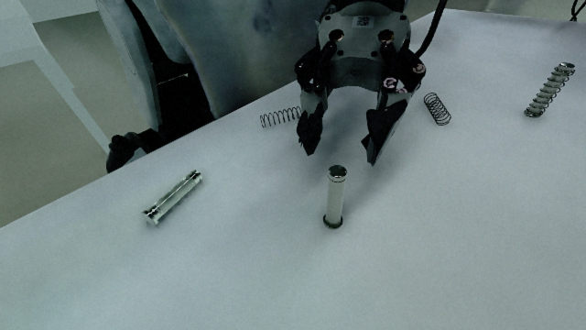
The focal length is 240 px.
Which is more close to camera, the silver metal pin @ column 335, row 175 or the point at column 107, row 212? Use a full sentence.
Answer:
Weighing the silver metal pin @ column 335, row 175 against the point at column 107, row 212 for camera distance, the nearer is the silver metal pin @ column 335, row 175.
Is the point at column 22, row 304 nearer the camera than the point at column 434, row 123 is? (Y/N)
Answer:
Y
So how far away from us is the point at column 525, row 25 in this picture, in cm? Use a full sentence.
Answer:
Measured from the camera, the point at column 525, row 25 is 51.7 cm away.
